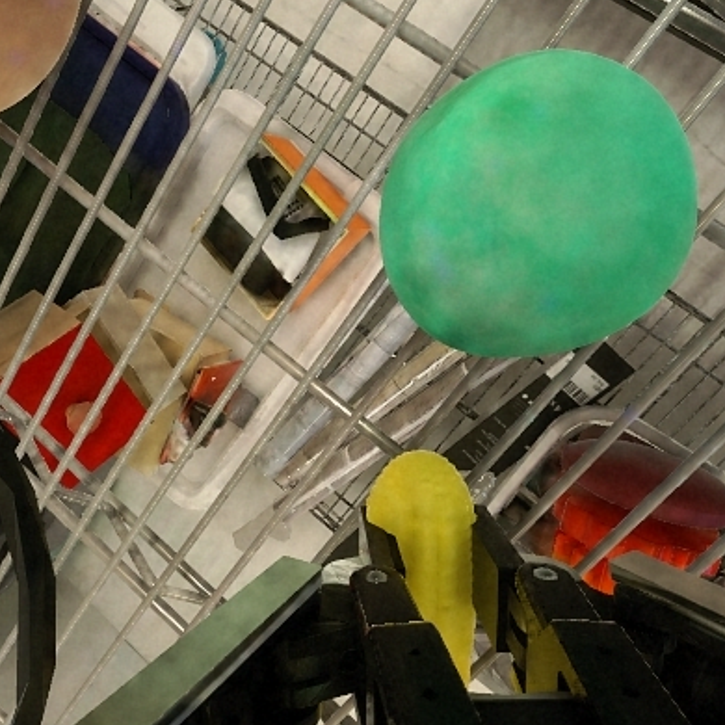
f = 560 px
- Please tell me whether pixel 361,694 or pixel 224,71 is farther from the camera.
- That's pixel 224,71.
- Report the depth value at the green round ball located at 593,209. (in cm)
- About 10.1 centimetres.
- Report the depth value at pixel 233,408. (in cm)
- Pixel 233,408 sits about 65.3 centimetres away.
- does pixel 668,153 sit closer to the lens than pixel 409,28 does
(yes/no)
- yes
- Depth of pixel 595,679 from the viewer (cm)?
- 8.6 centimetres.
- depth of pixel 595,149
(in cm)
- That's 10.0 centimetres.
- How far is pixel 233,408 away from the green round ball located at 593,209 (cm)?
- Estimated: 59.1 centimetres.
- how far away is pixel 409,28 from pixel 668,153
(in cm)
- roughly 9.2 centimetres
